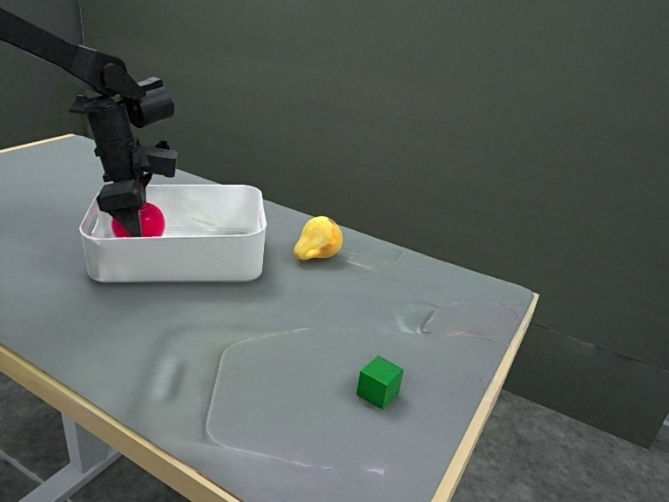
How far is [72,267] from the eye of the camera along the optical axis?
0.875 m

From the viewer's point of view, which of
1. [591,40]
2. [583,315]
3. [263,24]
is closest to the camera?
[591,40]

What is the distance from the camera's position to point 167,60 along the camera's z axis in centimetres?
206.1

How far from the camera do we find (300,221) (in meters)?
1.110

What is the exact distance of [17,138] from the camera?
218.9cm

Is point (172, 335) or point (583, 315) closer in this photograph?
point (172, 335)

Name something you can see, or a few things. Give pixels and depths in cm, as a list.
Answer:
- white bin (214, 226): 102.5 cm
- green block (374, 377): 65.6 cm
- yellow pear (327, 237): 94.0 cm

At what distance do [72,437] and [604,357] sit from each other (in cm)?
151.2

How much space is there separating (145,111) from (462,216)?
112.7 centimetres

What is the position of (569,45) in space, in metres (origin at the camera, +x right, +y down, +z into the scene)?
(0.604, -0.528, 1.394)

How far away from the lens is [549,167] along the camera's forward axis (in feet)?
5.019

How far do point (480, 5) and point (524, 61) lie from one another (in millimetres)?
192

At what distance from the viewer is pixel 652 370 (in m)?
1.601

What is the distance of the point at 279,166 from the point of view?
199.0 centimetres

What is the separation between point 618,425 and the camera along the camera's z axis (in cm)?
172.1

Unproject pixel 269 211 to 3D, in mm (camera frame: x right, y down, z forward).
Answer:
(-136, -83, 1139)

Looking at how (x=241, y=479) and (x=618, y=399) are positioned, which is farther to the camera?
(x=618, y=399)

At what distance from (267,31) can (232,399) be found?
1.469 meters
